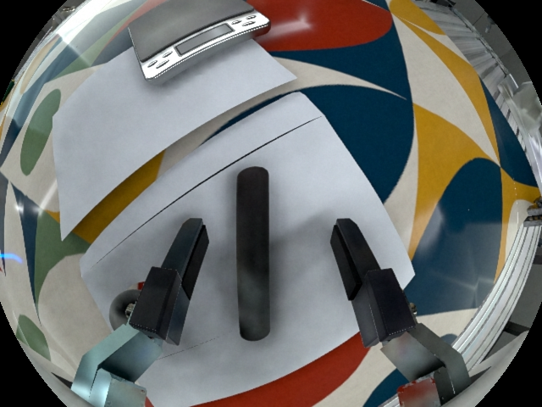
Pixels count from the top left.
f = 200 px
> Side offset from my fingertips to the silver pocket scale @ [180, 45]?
2.6 in to the left
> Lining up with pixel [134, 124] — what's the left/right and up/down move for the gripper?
3.8 in to the left, 2.1 in up
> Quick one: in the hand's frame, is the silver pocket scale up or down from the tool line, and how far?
4.3 in up
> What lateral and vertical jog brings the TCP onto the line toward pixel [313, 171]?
1.0 in to the right, 0.9 in up
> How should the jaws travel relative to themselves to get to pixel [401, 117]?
3.9 in to the right, 2.3 in up, 2.3 in forward
